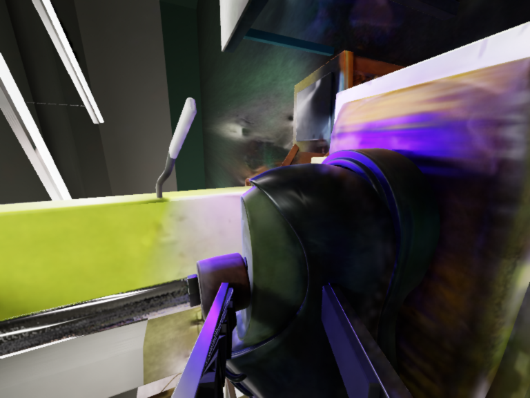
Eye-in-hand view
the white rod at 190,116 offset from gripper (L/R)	Left: 7cm.
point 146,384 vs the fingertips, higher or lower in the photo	Lower.
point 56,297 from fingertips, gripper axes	Left: 32cm, then down: 13cm, then forward: 19cm.
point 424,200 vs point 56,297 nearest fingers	Point 424,200.
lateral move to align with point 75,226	Left: 28cm.
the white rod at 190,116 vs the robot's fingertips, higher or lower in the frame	Higher.
